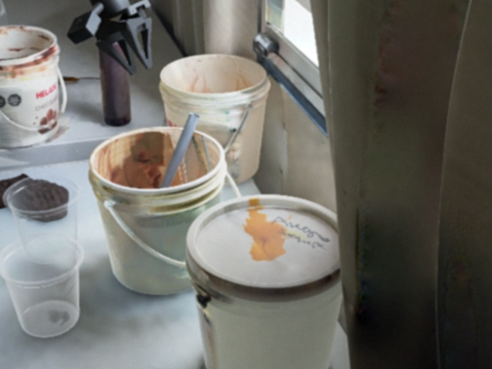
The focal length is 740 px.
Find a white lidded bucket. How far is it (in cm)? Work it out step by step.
Position in the image: (244, 368)
Endpoints: (199, 326), (331, 347)
Size in the image = √((331 − 199)² + (347 − 326)²) = 134 px
Real size ≈ 16.3 cm
Depth = focal length × real size ÷ size in the image = 740 × 16.3 ÷ 134 = 90.0 cm
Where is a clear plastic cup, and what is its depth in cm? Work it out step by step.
Position in the image: (53, 257)
Endpoints: (27, 235), (70, 327)
Size in the image = √((70 − 27)² + (327 − 235)²) = 102 px
Real size ≈ 14.4 cm
Depth = focal length × real size ÷ size in the image = 740 × 14.4 ÷ 102 = 104.5 cm
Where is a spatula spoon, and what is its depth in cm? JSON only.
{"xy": [169, 176], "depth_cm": 112.9}
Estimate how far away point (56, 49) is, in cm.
144.8
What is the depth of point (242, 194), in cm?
134.5
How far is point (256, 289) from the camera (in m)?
0.801
